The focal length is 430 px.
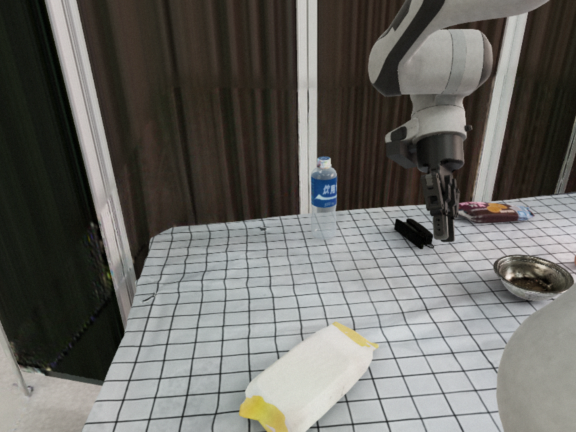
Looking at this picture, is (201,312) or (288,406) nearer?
(288,406)

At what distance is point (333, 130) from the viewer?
3.876 feet

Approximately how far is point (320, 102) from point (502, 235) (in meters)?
0.56

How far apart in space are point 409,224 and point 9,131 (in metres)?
1.00

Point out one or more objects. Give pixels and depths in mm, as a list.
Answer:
- clear water bottle (322, 224): 1041 mm
- black stapler (412, 232): 1035 mm
- maroon snack bag (489, 210): 1113 mm
- steel bowl (552, 280): 867 mm

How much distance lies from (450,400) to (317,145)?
74.2 centimetres

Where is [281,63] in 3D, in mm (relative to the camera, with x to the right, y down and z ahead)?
(-16, -382, 1082)

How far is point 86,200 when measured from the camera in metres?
1.05

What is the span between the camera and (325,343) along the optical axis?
67.5cm

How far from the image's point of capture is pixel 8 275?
4.025ft

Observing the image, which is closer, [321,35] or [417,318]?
[417,318]

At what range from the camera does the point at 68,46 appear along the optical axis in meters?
0.90

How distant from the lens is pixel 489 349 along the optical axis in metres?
0.73

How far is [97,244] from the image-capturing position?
3.626 feet

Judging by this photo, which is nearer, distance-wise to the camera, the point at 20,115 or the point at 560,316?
the point at 560,316

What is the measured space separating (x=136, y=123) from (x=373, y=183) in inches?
26.40

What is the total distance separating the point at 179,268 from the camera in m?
0.97

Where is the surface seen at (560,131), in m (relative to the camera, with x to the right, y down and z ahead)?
(0.857, -0.267, 1.401)
